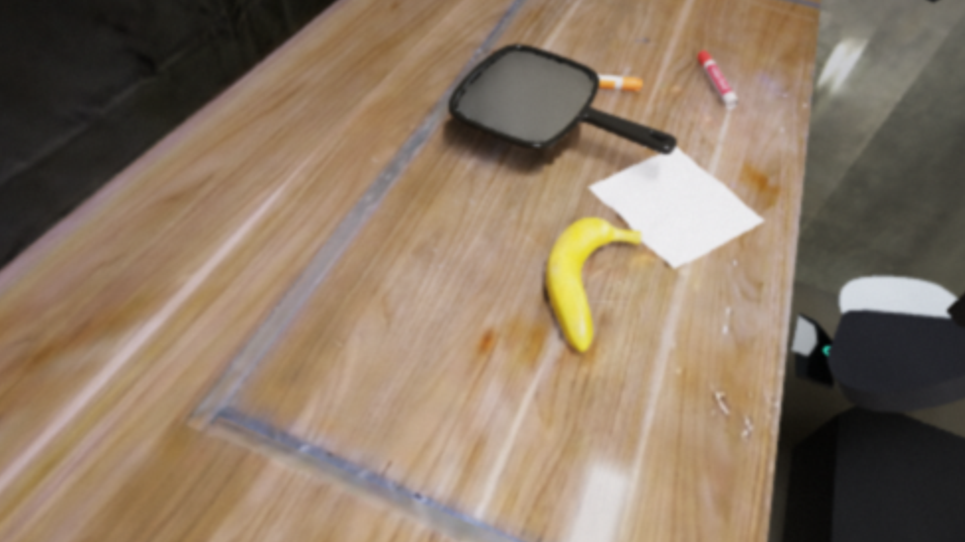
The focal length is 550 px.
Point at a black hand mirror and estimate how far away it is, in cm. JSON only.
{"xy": [560, 91], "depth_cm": 68.3}
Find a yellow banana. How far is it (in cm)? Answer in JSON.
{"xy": [572, 291], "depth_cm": 52.8}
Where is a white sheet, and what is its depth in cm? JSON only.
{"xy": [704, 212], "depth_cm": 65.4}
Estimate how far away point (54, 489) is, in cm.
42.2
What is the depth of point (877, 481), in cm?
112.6
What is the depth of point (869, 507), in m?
1.09
